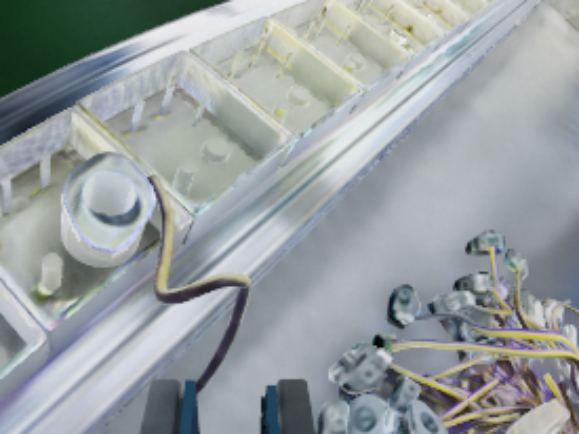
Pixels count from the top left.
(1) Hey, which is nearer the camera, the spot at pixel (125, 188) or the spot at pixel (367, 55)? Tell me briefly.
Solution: The closer one is the spot at pixel (125, 188).
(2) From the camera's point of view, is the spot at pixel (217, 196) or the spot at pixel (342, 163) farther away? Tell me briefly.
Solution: The spot at pixel (342, 163) sits farther back.
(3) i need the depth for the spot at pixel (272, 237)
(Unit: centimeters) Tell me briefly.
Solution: It's roughly 17.2 cm from the lens.
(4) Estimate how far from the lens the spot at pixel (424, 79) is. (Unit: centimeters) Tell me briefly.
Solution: Estimated at 27.3 cm.
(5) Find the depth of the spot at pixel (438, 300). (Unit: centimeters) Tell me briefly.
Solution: Looks like 33.4 cm.
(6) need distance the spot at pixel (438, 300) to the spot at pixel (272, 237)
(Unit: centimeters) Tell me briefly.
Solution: My estimate is 19.7 cm.
